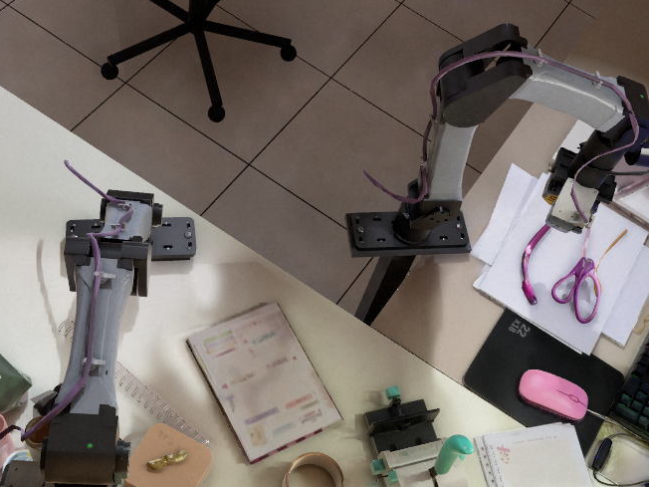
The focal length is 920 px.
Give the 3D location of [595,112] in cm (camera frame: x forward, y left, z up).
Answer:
(126.1, -37.1, 18.0)

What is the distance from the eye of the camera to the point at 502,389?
4.814ft

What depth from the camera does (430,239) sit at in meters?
1.562

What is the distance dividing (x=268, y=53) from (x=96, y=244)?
1.787 m

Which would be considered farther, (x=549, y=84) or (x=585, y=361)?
(x=585, y=361)

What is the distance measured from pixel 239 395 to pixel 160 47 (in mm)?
1557

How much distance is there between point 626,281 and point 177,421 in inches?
32.13

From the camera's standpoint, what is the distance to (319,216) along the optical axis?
97.23 inches

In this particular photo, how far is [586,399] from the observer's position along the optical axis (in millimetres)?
1466

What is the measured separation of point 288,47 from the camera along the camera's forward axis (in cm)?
267.2

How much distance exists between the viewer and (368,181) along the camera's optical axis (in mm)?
2556

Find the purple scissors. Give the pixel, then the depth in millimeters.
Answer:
(585, 266), 1573 millimeters

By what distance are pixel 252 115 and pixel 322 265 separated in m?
0.507

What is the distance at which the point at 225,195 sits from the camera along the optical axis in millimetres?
2454

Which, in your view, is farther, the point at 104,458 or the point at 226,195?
the point at 226,195

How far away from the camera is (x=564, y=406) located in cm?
144.3

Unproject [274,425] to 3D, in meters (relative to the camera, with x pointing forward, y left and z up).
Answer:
(1.362, 0.074, -0.269)

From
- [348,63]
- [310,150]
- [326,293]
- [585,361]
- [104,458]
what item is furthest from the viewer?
[348,63]
